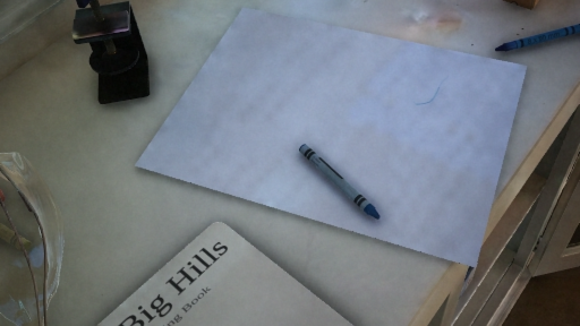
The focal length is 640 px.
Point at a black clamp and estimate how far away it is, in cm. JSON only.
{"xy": [120, 35], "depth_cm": 52.7}
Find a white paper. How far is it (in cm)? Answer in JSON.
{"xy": [420, 122], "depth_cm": 53.4}
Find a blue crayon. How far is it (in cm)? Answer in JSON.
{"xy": [338, 182], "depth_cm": 49.3}
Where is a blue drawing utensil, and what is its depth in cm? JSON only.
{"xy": [509, 48], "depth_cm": 57.7}
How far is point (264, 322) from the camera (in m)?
0.42
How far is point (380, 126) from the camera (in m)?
0.53
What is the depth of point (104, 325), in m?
0.42
